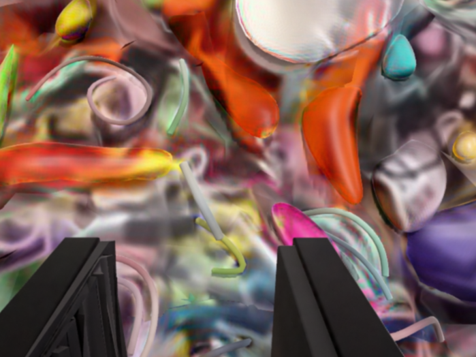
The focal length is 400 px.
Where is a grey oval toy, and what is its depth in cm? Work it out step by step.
Pixel: (421, 169)
Edges: (392, 154), (433, 215)
Size in the image = √((433 - 392)² + (215 - 154)²) = 73 px
Real size ≈ 2.7 cm
Distance from the camera = focal length × real size / size in the image = 400 × 2.7 / 73 = 14.8 cm
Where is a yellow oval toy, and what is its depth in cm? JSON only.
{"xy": [69, 22], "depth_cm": 15.0}
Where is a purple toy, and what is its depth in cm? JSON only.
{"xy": [472, 245], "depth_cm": 14.0}
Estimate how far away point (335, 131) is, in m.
0.142
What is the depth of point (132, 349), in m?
0.099
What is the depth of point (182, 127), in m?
0.144
